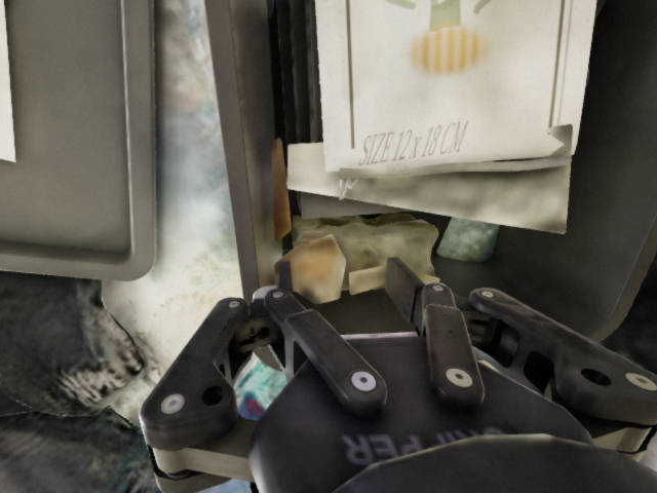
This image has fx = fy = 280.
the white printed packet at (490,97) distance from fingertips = 13cm
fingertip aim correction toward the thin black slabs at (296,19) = Left: 2cm and up: 14cm
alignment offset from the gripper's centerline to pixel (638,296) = Right: 23cm and down: 3cm
